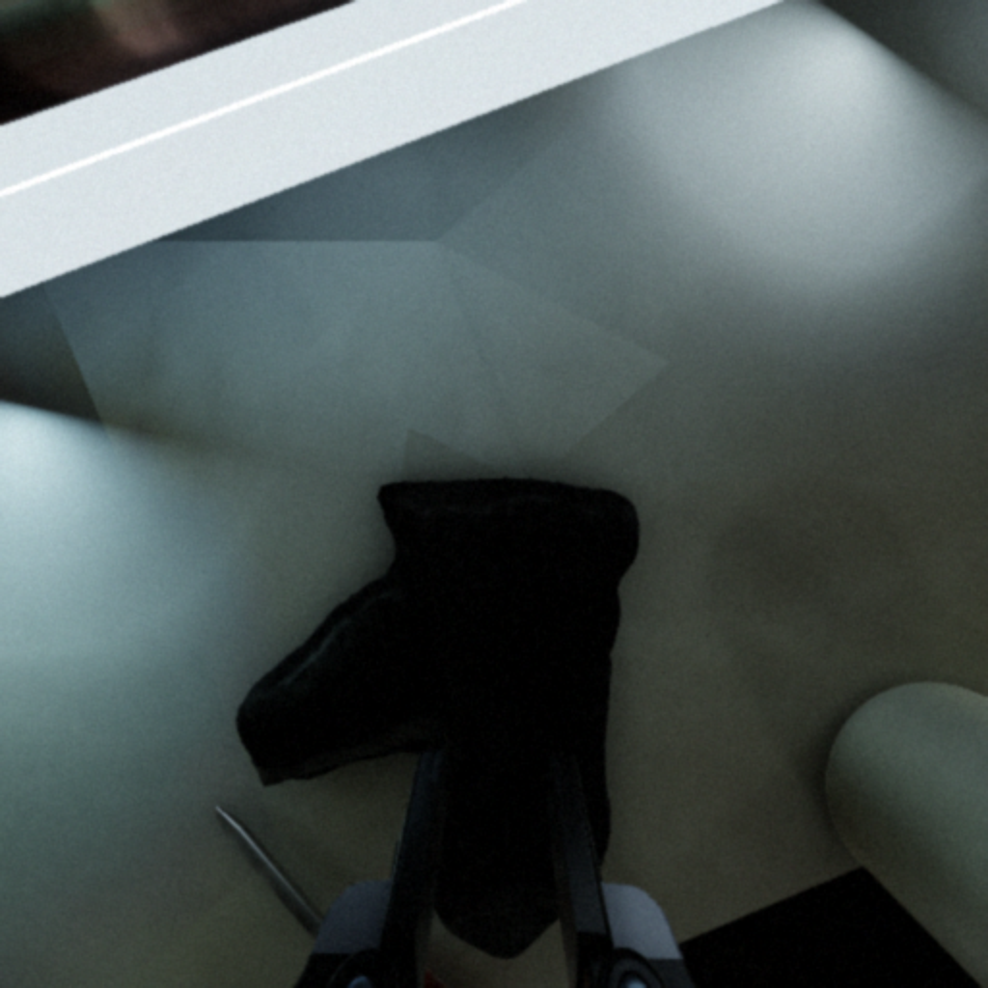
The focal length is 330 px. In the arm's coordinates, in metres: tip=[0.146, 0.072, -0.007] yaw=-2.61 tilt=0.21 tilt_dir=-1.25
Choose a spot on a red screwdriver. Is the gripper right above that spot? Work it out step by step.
Red screwdriver: at (261, 855)
Spot straight below the gripper: (493, 726)
Gap right in the image ≈ -0.091 m
Gap up in the image ≈ -0.060 m
Image right, in the arm's axes = (cos(yaw), sin(yaw)) = (cos(-2.61), sin(-2.61)) = (-0.862, -0.507)
Image up, in the arm's axes = (-sin(yaw), cos(yaw)) = (0.507, -0.862)
Move = gap right × image right + gap up × image up = -0.091 × (-0.862, -0.507) + (-0.060) × (0.507, -0.862) = (0.048, 0.098) m
New position = tip + move = (0.146, 0.072) + (0.048, 0.098) = (0.194, 0.170) m
Length of the move = √(0.048² + 0.098²) = 0.109 m
Lined up (within 0.02 m)? 0.109 ≥ 0.02, so no
